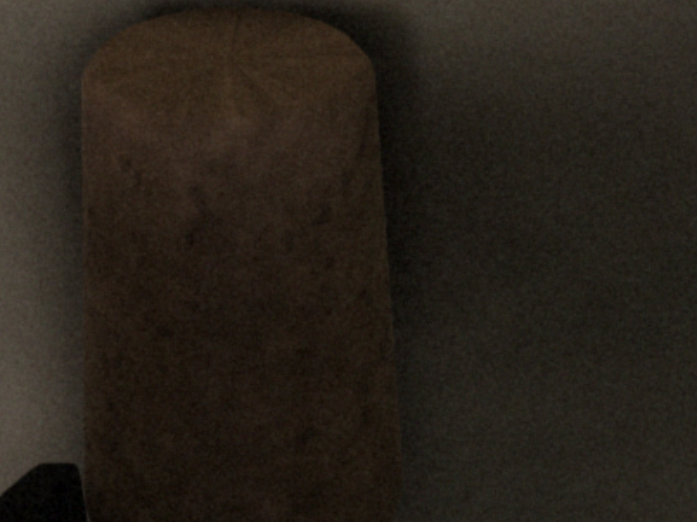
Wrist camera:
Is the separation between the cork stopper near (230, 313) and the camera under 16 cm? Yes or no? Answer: Yes.
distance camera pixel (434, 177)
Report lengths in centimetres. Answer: 8.2 cm.
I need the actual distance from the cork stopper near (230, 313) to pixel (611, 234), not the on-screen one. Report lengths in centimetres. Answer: 3.3 cm.
